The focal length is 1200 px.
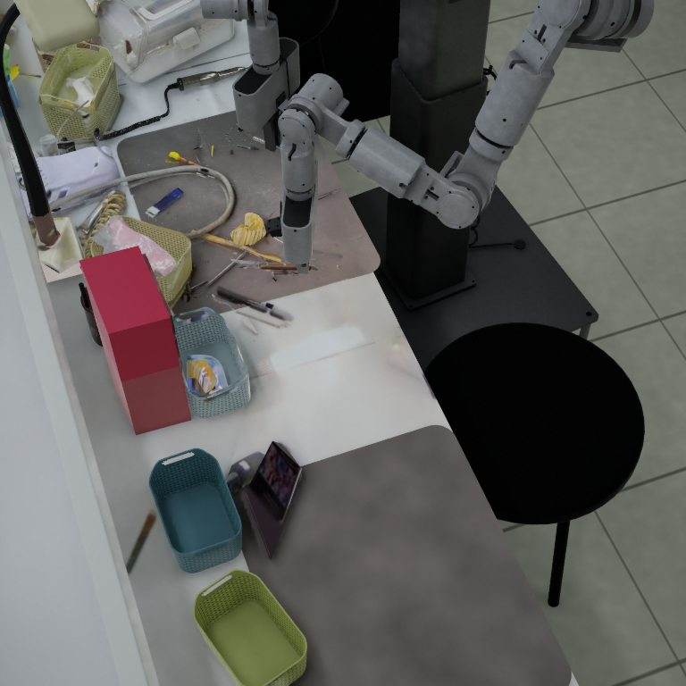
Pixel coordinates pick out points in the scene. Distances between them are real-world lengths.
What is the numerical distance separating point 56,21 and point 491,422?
1081mm

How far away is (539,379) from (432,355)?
0.320m

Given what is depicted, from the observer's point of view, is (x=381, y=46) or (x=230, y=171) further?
(x=381, y=46)

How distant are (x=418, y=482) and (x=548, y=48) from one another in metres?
0.678

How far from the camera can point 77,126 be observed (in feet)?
7.489

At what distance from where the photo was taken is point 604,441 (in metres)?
2.225

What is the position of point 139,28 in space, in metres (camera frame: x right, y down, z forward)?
(-0.397, -0.615, 2.339)

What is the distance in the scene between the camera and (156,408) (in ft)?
6.172

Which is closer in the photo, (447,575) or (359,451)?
(447,575)

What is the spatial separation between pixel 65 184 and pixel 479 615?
1.080 m

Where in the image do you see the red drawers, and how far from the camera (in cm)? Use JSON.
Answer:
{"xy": [117, 300], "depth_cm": 173.9}

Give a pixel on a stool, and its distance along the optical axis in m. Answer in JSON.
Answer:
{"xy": [531, 396], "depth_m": 2.287}

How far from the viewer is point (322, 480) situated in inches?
73.49

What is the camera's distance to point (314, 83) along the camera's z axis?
180.3 centimetres

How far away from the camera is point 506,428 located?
2244 mm

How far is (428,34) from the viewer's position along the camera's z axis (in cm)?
207.6

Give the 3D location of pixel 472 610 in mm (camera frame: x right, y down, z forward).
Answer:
(188, 388, 1736)

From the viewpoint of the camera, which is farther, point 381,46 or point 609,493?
point 381,46

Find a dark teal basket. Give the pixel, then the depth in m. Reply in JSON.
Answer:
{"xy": [202, 529], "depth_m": 1.817}

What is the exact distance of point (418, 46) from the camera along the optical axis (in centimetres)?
213.2
